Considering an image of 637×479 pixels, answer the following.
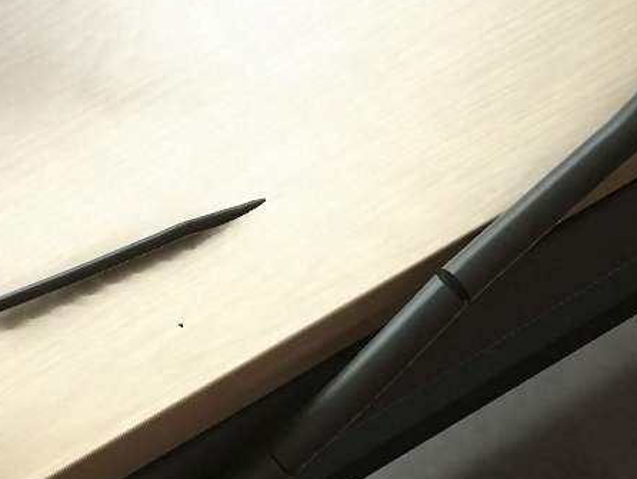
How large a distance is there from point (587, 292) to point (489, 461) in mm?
162

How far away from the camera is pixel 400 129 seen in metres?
0.819

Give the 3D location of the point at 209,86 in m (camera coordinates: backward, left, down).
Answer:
(-0.846, 0.045, -0.064)

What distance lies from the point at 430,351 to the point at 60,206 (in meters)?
0.160

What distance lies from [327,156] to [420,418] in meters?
0.655

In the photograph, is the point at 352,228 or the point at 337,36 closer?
the point at 352,228

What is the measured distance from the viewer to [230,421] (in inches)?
30.71

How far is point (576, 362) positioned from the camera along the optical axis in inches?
62.87

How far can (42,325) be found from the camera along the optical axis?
78.6cm

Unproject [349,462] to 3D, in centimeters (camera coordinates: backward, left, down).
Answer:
(-143.3, -2.2, 15.7)

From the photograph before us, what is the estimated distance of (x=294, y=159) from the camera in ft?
2.682

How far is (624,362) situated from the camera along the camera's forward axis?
1.590 m

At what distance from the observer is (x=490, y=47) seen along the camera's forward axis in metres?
0.838

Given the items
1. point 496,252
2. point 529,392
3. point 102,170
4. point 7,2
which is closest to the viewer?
point 496,252

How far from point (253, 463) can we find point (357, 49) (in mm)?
183

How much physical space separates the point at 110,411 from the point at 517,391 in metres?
0.864

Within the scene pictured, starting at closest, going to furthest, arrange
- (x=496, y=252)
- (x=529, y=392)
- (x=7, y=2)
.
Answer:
(x=496, y=252)
(x=7, y=2)
(x=529, y=392)

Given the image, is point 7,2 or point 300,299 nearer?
point 300,299

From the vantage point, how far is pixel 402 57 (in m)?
0.841

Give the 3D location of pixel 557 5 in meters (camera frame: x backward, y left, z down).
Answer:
(-0.847, -0.100, -0.098)

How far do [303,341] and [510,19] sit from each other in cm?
17.2

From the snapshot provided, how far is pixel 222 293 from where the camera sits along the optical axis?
784 mm

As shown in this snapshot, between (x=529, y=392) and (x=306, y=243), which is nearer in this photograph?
(x=306, y=243)
